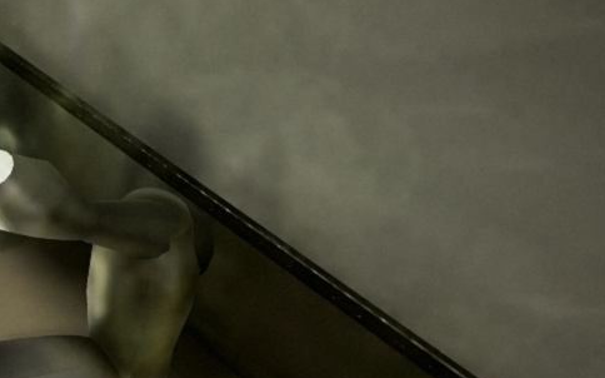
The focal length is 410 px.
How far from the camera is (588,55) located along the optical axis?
0.506ft

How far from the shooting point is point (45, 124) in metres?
0.34

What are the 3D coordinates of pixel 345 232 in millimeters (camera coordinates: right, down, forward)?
(25, 25, 243)

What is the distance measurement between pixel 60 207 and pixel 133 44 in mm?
205

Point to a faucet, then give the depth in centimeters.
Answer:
[51, 209], 9.9 centimeters

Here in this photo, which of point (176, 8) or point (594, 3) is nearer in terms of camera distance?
point (594, 3)

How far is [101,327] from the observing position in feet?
0.58

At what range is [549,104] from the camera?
167 millimetres

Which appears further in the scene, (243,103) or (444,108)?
(243,103)

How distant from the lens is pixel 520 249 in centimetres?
19.6

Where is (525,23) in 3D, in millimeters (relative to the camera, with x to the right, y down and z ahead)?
(86, -64, 159)

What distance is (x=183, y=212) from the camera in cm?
17.0

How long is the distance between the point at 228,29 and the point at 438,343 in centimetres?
21.5

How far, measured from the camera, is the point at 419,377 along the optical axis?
0.808 feet

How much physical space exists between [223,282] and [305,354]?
0.07 m

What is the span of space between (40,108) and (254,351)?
270mm

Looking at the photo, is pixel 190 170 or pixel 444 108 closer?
pixel 444 108

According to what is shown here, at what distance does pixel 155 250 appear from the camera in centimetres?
15.4
